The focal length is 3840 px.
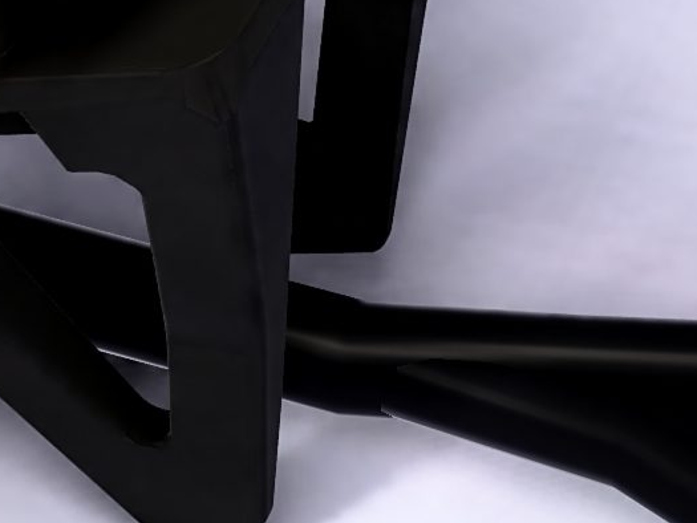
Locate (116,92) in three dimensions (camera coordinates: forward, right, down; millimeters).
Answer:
(341, -21, -15)

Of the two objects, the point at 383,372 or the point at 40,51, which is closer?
the point at 40,51

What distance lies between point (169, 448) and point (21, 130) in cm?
4.6

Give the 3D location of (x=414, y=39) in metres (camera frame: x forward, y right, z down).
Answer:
(0.421, 0.007, -0.024)

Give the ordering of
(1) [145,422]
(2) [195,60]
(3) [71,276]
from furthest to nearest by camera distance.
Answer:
(3) [71,276] → (1) [145,422] → (2) [195,60]

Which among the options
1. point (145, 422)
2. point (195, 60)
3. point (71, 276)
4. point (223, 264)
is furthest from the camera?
point (71, 276)

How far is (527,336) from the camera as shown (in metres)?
0.42

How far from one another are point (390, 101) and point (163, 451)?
0.172ft

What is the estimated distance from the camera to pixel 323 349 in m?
0.42

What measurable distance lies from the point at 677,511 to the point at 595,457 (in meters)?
0.01

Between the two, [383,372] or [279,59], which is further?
[383,372]

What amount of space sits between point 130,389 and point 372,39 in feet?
0.16

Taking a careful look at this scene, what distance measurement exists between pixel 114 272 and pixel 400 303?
0.03 m

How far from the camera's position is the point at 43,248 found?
0.42 metres

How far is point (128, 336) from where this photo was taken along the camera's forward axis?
0.42 meters

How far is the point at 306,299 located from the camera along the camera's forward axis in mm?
420

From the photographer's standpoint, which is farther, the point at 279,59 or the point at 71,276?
the point at 71,276

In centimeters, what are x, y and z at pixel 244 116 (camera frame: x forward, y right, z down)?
(34.5, -0.9, -1.3)

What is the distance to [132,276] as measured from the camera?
0.42 m

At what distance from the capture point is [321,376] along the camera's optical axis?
417 millimetres

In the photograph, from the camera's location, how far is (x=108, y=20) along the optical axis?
1.142 ft

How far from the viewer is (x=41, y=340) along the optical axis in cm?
39.0
